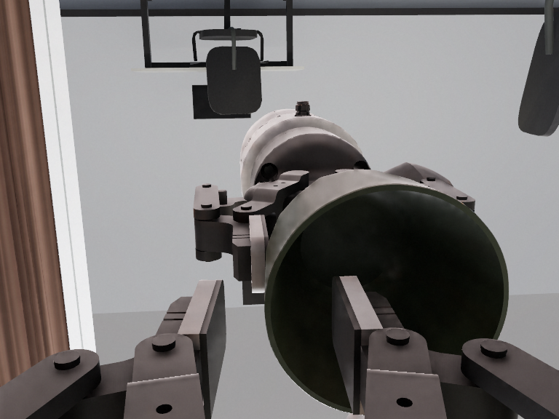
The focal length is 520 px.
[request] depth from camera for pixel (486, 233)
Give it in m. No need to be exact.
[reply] 0.16
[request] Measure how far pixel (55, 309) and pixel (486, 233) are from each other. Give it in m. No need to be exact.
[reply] 1.14
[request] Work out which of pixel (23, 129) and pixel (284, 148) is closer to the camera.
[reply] pixel (284, 148)
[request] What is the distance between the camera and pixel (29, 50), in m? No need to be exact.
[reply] 1.02
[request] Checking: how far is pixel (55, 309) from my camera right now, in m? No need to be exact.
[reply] 1.13
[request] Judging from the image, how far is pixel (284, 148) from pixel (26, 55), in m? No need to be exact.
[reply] 0.90
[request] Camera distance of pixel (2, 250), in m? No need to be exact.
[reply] 1.01
